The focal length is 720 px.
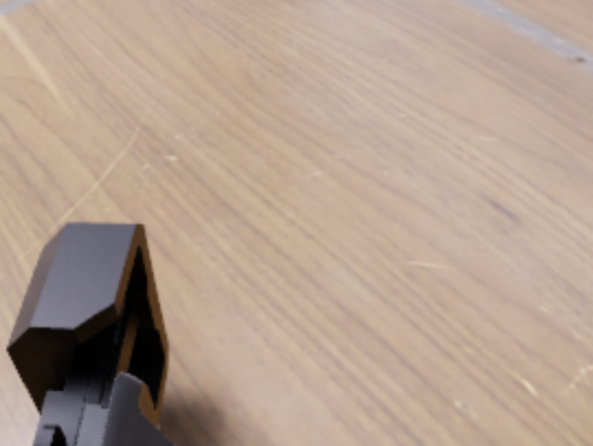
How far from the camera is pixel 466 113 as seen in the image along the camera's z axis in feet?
1.115

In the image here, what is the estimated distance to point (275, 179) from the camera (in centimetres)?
30.9

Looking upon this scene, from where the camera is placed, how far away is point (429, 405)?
8.75 inches

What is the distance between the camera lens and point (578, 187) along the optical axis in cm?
29.8

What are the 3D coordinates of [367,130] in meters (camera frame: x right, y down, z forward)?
(0.033, -0.043, 0.331)

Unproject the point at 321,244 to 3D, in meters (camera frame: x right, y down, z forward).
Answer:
(0.010, 0.009, 0.278)

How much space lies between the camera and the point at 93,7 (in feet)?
1.489

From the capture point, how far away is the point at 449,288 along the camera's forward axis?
0.258 metres

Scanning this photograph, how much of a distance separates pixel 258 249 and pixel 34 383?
0.125 meters

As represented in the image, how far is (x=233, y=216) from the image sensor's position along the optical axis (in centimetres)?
29.3

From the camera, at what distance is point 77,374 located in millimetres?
173

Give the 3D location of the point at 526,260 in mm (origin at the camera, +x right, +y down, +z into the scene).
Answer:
(88, 13, 267)

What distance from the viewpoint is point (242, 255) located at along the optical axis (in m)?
0.276
